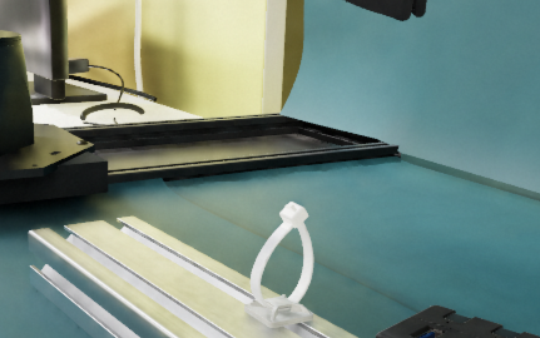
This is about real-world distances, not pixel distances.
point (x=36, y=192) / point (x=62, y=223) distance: 2.9 cm
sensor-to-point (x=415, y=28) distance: 76.1 cm
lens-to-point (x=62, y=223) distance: 52.9 cm
